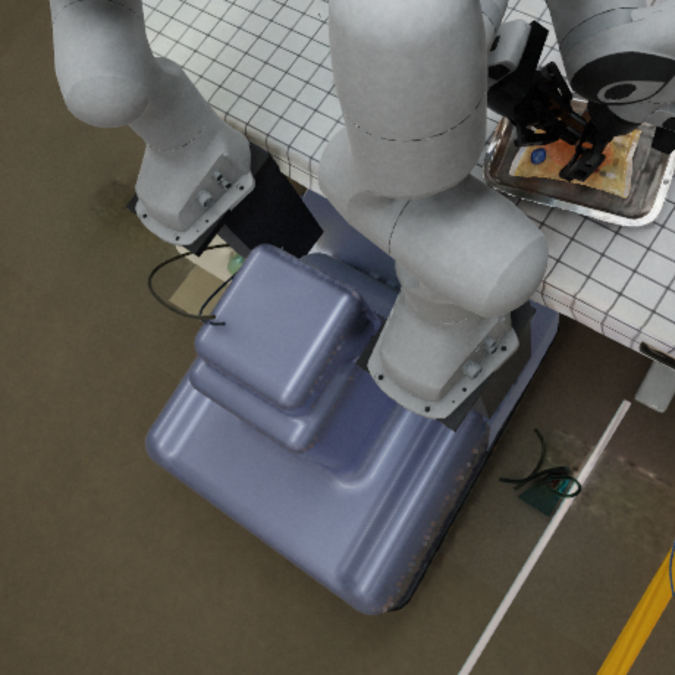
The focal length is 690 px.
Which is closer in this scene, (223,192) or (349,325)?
(349,325)

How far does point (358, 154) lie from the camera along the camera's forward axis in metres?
0.533

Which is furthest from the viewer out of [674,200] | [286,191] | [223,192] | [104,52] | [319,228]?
[319,228]

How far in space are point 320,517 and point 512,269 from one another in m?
0.852

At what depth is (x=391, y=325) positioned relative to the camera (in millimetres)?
923

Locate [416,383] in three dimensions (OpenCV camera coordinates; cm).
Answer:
(10.3, 6.0, 91.4)

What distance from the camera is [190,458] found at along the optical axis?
1429 mm

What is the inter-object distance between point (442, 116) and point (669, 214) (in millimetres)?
630

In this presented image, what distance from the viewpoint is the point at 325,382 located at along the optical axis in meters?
1.045

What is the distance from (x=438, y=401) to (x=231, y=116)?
0.621 m

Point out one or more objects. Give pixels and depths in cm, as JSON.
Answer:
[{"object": "steel tray", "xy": [646, 168], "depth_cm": 97.1}]

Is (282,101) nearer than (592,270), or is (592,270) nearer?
(592,270)

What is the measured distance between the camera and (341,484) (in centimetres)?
133.0

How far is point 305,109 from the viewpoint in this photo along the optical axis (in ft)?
3.793

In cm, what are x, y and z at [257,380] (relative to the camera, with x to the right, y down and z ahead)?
(-11.6, 6.2, 101.7)

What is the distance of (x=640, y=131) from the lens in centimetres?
97.3

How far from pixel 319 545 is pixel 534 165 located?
780 millimetres

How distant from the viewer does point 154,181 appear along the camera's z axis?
1.076 meters
